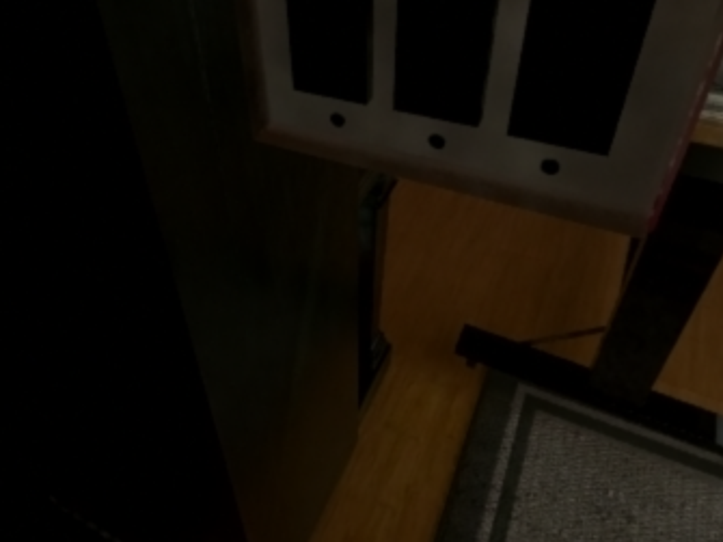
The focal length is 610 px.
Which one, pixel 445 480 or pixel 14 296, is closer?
pixel 14 296

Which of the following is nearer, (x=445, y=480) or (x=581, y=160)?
(x=581, y=160)

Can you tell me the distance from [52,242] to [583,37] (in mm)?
514

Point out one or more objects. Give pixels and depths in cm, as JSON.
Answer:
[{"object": "light switch plate", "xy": [573, 18], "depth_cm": 19.6}]

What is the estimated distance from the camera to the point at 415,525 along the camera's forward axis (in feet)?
4.238

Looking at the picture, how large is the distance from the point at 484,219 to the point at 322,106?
1.671 m

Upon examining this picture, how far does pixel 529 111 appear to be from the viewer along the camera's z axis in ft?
0.736

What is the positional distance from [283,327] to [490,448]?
2.615 feet

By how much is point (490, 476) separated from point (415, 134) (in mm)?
1211

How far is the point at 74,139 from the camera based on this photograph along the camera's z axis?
16.76 inches

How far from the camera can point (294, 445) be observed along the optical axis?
940mm

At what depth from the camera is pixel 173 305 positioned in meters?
0.519

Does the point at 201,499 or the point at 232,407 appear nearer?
the point at 232,407

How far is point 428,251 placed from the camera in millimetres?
1799

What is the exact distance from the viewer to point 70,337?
2.288ft

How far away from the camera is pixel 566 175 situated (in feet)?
0.808

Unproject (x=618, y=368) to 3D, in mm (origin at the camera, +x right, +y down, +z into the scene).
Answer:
(465, 166, 1249)

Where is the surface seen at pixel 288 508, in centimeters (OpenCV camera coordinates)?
(-12.4, 36.1, 101.3)
